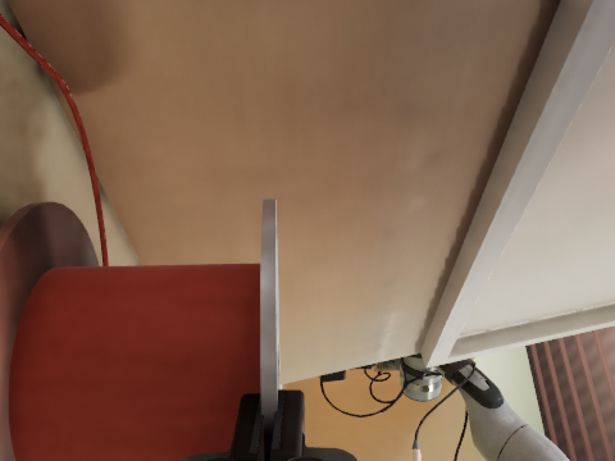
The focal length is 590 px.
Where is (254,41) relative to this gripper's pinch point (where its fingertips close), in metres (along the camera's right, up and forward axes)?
(-0.013, 0.133, 0.086)

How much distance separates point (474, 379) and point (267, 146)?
1.013 m

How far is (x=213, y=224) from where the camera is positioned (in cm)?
35.7

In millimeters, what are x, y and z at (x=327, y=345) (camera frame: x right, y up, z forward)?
(20, -113, 583)

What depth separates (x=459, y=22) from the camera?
26.5cm

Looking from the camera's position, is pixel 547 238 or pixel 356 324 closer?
pixel 547 238

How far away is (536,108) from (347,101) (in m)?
0.101

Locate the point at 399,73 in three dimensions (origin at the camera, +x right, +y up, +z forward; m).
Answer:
(0.044, 0.075, 0.284)

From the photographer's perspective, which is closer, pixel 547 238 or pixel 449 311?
pixel 547 238

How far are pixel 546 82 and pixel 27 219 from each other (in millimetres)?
244

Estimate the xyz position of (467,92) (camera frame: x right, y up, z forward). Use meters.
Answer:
(0.083, 0.072, 0.307)

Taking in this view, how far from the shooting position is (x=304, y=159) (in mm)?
324

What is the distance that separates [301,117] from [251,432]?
189mm

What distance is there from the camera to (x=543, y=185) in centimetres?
41.0

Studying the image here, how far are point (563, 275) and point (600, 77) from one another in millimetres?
293

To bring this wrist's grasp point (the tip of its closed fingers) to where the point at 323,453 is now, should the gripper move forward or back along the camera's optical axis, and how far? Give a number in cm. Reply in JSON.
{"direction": "back", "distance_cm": 3.2}

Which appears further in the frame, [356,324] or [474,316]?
[474,316]

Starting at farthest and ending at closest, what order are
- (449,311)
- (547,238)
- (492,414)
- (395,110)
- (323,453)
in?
(492,414), (449,311), (547,238), (395,110), (323,453)

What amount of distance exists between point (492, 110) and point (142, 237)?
214 mm

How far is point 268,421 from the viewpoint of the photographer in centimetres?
14.4

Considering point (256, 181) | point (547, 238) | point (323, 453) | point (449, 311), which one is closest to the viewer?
point (323, 453)

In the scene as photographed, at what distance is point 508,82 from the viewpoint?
0.308 metres

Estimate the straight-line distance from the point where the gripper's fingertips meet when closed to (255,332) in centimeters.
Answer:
2.7

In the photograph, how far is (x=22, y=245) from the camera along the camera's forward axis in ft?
0.569

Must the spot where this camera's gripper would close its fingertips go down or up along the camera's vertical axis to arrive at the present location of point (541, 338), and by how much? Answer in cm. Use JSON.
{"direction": "down", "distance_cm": 6.9}

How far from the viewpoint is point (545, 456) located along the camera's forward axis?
3.529 ft

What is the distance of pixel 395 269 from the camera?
47.1 cm
